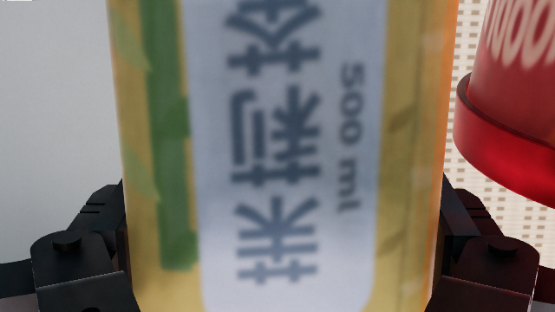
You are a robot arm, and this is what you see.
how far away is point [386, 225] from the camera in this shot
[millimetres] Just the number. 113
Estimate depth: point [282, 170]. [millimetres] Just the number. 109
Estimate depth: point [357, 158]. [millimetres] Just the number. 108
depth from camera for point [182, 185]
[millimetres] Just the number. 111
